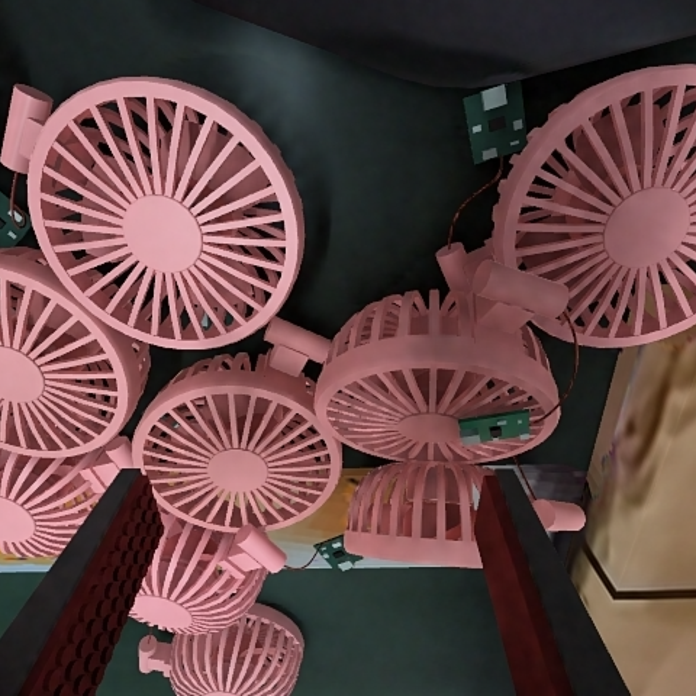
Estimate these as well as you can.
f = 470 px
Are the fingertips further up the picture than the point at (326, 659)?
yes
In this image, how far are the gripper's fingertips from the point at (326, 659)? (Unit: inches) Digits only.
12.2
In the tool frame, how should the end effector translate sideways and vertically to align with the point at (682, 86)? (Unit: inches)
4.1 to the right and 3.7 up
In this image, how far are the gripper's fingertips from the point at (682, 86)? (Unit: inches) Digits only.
6.0
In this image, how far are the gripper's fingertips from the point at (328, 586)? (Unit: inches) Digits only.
8.9
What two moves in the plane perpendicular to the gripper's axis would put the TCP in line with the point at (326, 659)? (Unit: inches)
0.5 to the left and 11.6 down
